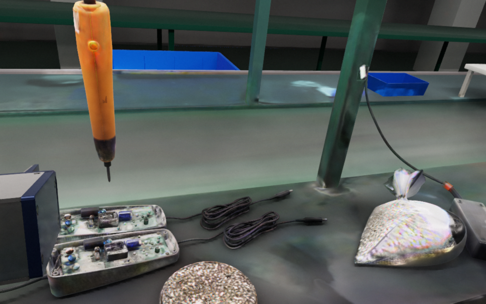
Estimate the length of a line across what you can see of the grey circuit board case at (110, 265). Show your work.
Physical span ≈ 7.3 cm
Edge pixels: (103, 236), (115, 282)
Apparent span = √((115 − 103)² + (282 − 236)²) = 48 px
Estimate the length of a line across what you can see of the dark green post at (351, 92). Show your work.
Physical span ≈ 5.4 cm
Edge pixels: (336, 89), (362, 95)
Apparent span = √((362 − 336)² + (95 − 89)²) = 27 px
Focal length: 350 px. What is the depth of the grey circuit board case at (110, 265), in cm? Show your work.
Distance from the camera = focal length × physical span ÷ apparent span = 350 × 7.3 ÷ 48 = 53.2 cm
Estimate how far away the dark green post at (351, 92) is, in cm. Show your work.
Distance from the camera = focal length × physical span ÷ apparent span = 350 × 5.4 ÷ 27 = 70.0 cm
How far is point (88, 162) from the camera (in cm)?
84.3
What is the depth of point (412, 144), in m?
1.127
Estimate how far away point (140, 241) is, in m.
0.556
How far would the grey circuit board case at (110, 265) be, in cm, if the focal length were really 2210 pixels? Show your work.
Distance from the camera = focal length × physical span ÷ apparent span = 2210 × 7.3 ÷ 48 = 336.1 cm
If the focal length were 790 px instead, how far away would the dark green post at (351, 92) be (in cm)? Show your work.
Distance from the camera = focal length × physical span ÷ apparent span = 790 × 5.4 ÷ 27 = 158.0 cm
